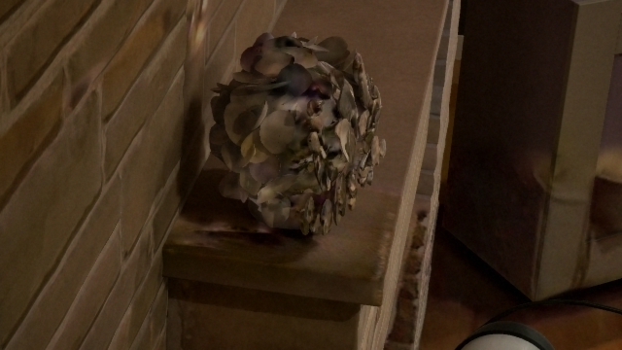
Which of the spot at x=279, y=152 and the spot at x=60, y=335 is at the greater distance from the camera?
spot at x=279, y=152

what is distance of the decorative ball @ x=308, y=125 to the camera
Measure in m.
1.69

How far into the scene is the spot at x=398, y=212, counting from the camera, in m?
1.84

